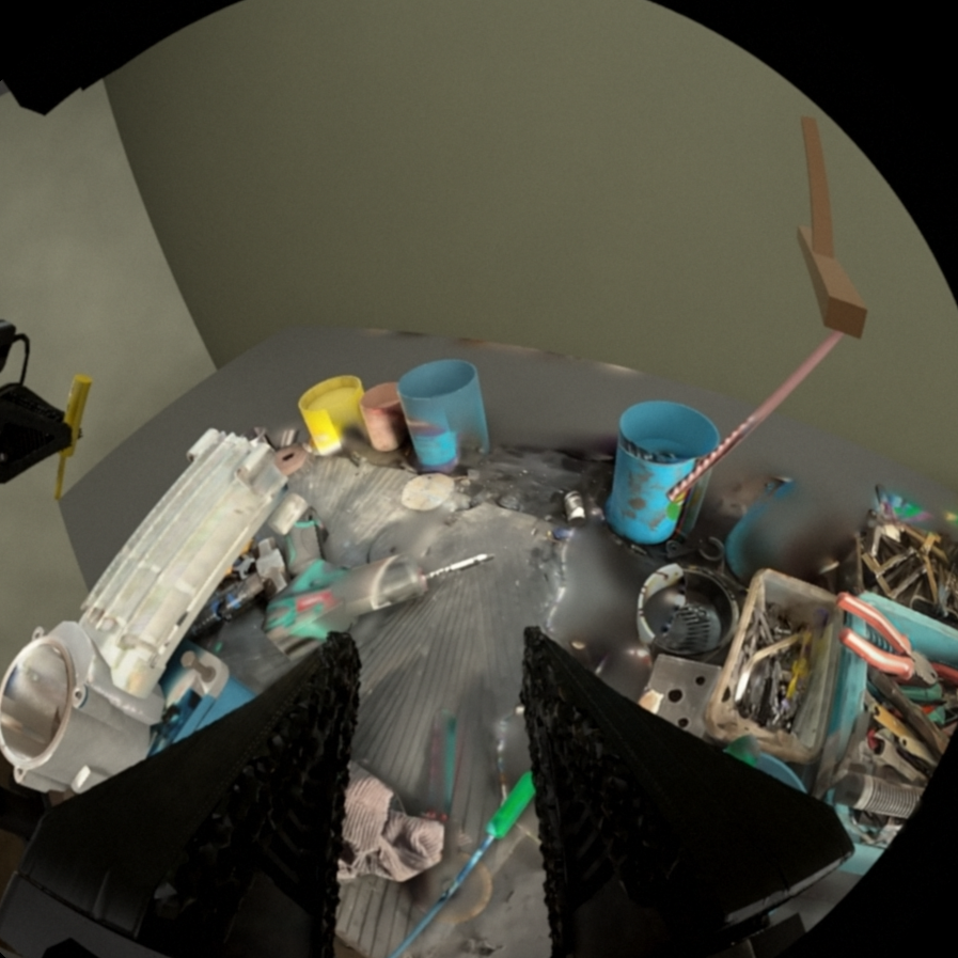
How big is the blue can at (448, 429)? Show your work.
Physical size ≈ 16.0 cm
Edges: (432, 362), (460, 473)
Apparent size = √((460 − 432)² + (473 − 362)²) = 114 px
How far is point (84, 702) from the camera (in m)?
0.152
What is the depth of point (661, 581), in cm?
38.0
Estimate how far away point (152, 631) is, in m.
0.207
